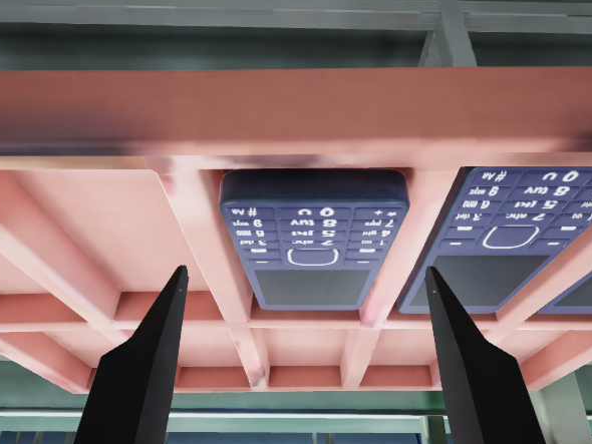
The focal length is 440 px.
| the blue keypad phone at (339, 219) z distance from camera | 13.1 centimetres |
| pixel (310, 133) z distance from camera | 11.9 centimetres |
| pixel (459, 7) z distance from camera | 67.8 centimetres |
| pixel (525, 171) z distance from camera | 13.2 centimetres |
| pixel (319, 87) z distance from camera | 12.8 centimetres |
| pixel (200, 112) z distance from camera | 12.4 centimetres |
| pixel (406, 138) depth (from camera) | 11.7 centimetres |
